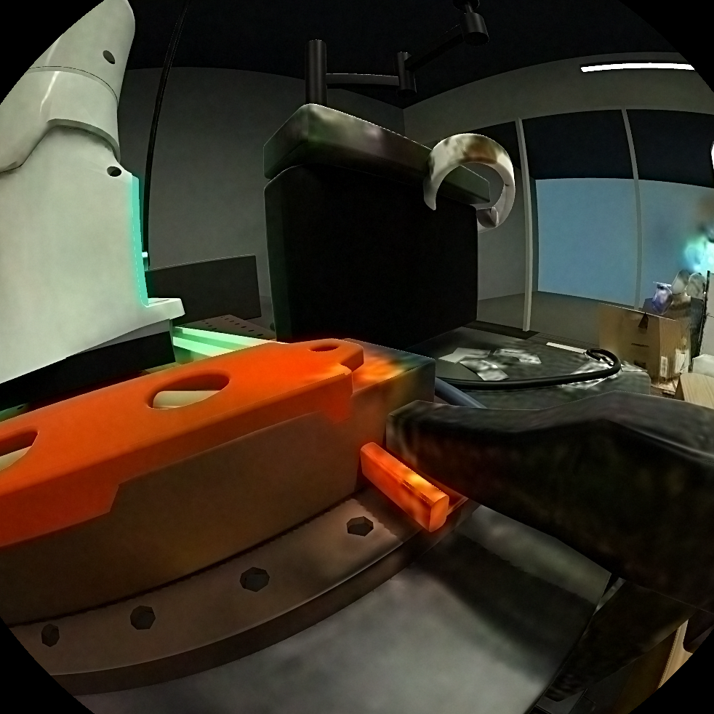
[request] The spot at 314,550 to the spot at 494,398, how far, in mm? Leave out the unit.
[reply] 116
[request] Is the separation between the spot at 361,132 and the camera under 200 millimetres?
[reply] Yes.
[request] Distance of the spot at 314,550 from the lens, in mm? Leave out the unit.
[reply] 53
